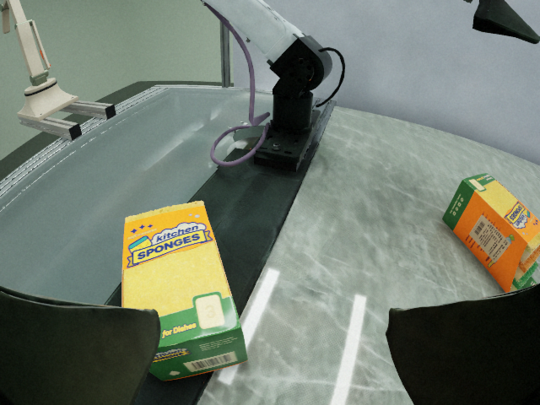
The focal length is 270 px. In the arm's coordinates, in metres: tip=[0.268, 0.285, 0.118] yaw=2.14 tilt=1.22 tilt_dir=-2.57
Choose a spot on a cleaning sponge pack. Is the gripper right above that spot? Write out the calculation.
Cleaning sponge pack: at (185, 260)
Where the gripper would land: (269, 385)
Error right in the image ≈ -0.058 m
Error up in the image ≈ 0.065 m
Image right, in the arm's axes = (cos(yaw), sin(yaw)) = (cos(2.14), sin(2.14)) = (-0.539, 0.842)
Image up, in the arm's axes = (-sin(yaw), cos(yaw)) = (-0.842, -0.539)
Move = error right × image right + error up × image up = -0.058 × (-0.539, 0.842) + 0.065 × (-0.842, -0.539) = (-0.023, -0.084) m
New position = tip + move = (0.268, 0.285) + (-0.023, -0.084) = (0.245, 0.201) m
Distance to move = √((-0.023)² + (-0.084)²) = 0.087 m
Lined up (within 0.02 m)? 0.087 ≥ 0.02, so no
